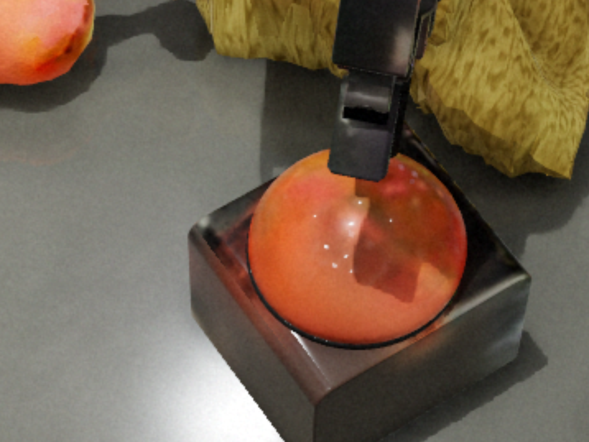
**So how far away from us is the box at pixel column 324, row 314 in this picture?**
Estimated at 93.3 centimeters.

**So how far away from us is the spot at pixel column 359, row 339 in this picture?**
About 93.9 centimeters.

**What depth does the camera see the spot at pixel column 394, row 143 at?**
90.1 centimeters or so.

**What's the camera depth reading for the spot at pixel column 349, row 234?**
About 92.6 centimeters from the camera.

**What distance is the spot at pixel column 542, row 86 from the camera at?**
Looks like 104.8 centimeters.

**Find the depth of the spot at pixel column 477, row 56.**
Depth: 104.3 centimeters.

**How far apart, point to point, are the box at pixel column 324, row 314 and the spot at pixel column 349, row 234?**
Just about 3.4 centimeters.

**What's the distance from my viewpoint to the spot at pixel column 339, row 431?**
Estimated at 97.5 centimeters.

